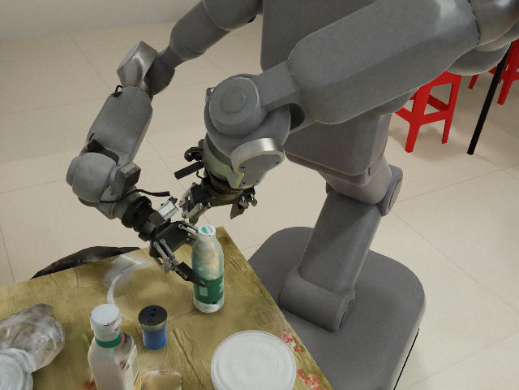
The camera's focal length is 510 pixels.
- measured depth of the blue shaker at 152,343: 87.7 centimetres
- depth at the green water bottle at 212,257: 88.5 centimetres
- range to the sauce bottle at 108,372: 73.6 centimetres
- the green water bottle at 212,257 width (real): 5.0 centimetres
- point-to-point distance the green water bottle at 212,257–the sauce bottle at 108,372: 25.1 centimetres
